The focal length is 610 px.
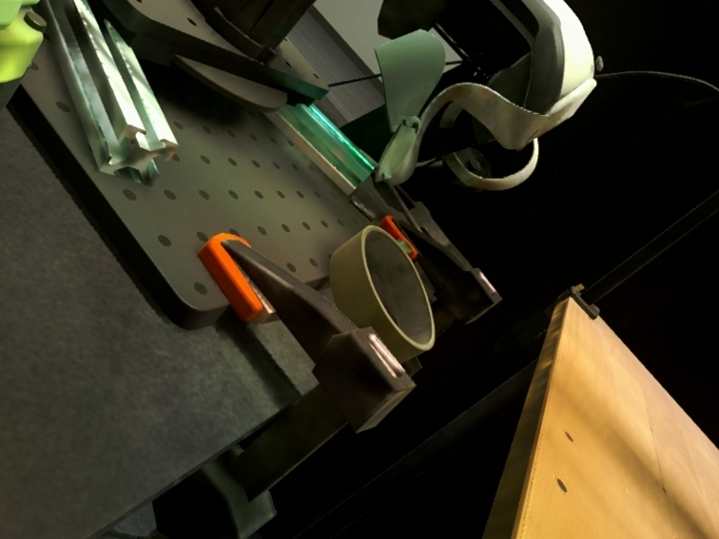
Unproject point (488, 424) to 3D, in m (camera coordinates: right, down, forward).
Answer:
(0.206, 0.247, 0.976)

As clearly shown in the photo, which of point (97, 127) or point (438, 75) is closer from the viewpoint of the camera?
point (97, 127)

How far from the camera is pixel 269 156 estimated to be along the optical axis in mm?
401

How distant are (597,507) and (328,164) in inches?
11.68

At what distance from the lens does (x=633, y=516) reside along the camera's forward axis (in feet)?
1.43

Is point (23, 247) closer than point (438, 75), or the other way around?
point (23, 247)

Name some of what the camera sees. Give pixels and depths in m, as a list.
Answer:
- tape roll (361, 247): 0.333 m
- white vr headset (545, 93): 0.460 m

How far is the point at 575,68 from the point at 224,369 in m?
0.39

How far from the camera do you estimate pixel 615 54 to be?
924mm

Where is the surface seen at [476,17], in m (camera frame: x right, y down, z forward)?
(0.100, -0.214, 0.518)

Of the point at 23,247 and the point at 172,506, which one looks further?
the point at 172,506

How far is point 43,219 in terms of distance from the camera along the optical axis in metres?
0.23

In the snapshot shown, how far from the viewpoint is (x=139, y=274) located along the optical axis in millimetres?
242

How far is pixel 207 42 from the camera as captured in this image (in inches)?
12.56

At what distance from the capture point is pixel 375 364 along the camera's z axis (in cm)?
23.7

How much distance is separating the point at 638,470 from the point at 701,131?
1.999 feet

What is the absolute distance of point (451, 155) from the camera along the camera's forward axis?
55.3 cm

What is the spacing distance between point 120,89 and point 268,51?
0.13 meters
